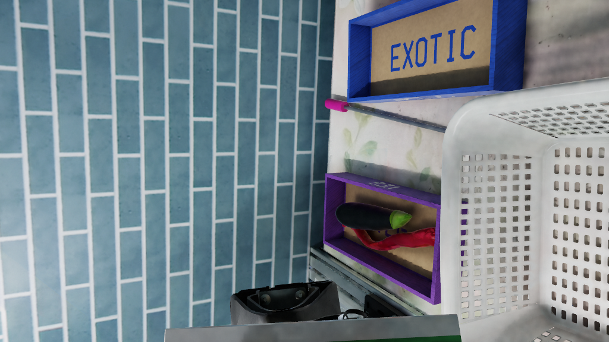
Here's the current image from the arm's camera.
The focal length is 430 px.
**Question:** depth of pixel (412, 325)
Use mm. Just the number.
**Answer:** 107

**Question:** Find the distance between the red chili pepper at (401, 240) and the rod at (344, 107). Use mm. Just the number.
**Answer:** 263

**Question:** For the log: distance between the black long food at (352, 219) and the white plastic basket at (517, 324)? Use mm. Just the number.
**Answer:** 286

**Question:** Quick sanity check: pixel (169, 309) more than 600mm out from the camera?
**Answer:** Yep.

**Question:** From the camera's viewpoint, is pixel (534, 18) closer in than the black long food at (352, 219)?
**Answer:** Yep.

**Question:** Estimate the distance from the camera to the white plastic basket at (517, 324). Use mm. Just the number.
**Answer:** 431

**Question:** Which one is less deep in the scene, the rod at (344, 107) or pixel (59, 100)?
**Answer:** pixel (59, 100)

